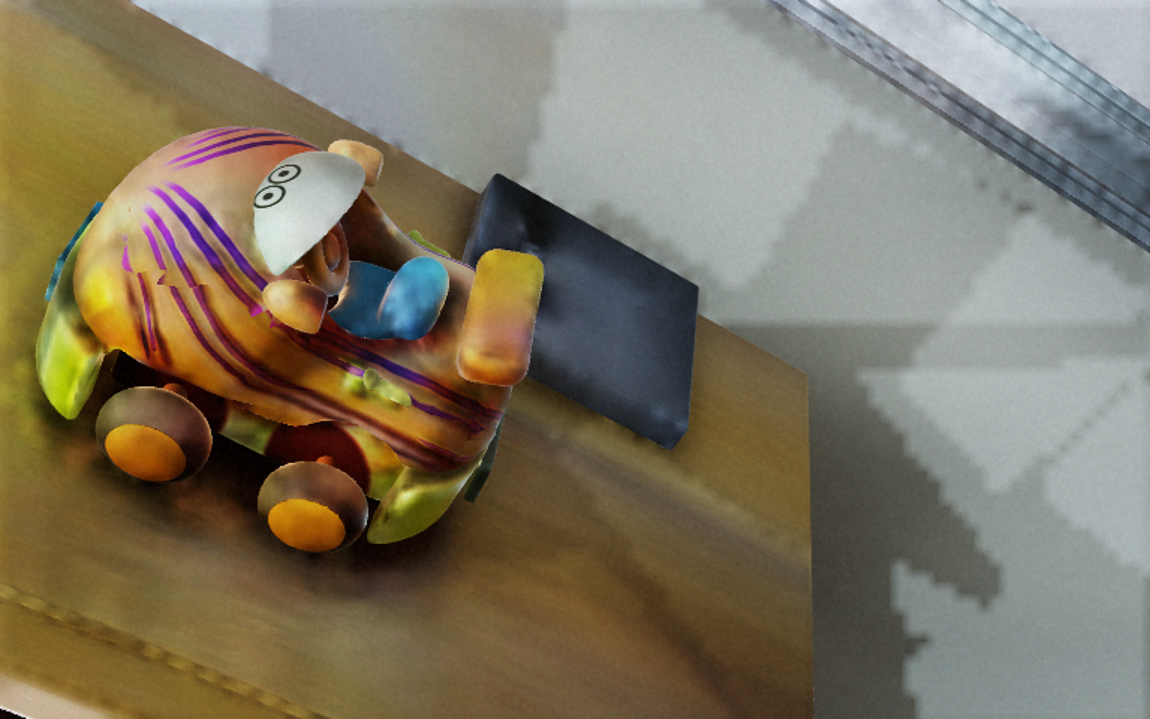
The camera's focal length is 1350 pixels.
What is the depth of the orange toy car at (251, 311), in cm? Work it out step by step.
True span ≈ 12.2 cm
Edges: (76, 233), (502, 423)
Span in the image = sqrt((502 - 76)^2 + (423 - 233)^2) = 466 px
Distance = focal length * true span / span in the image = 1350 * 12.2 / 466 = 35.3 cm
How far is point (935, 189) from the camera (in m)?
0.532
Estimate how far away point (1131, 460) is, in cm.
61.8
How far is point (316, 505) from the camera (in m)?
0.349
